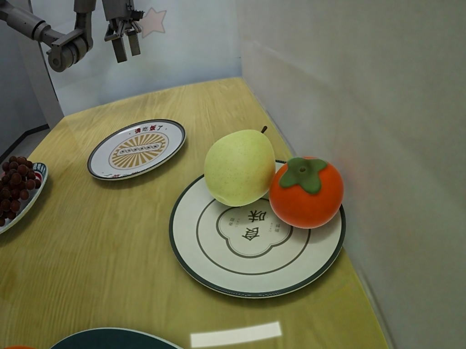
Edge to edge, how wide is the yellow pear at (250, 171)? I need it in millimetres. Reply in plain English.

The yellow pear at (250, 171) is roughly 73 mm across.

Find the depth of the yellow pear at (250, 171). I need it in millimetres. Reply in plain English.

The picture puts the yellow pear at (250, 171) at a depth of 215 mm.

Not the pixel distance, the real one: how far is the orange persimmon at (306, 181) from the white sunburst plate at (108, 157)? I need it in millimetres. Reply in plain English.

The 3D distance between the orange persimmon at (306, 181) and the white sunburst plate at (108, 157) comes to 337 mm.

